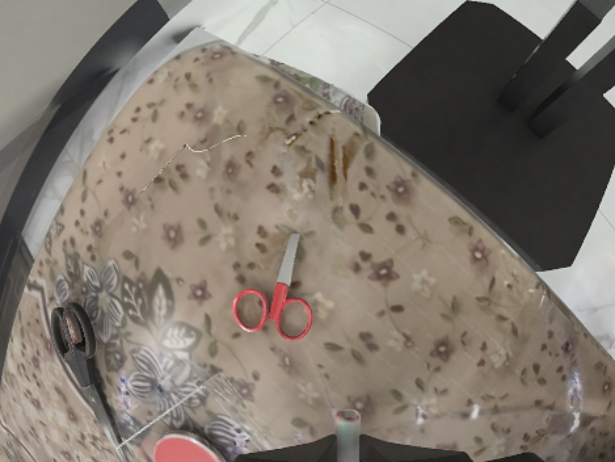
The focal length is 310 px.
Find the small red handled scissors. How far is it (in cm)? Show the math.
Pixel: (283, 272)
Opposite edges: (290, 236), (290, 341)
Size in the image = 341 - 236 = 105 px
Real size ≈ 4.7 cm
Distance = focal length × real size / size in the image = 310 × 4.7 / 105 = 13.9 cm
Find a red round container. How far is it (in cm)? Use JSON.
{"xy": [178, 450], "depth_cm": 13.0}
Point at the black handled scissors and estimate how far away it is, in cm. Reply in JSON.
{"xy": [87, 378], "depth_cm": 13.2}
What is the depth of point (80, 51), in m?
0.665
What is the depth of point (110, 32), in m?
0.717
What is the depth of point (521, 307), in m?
0.140
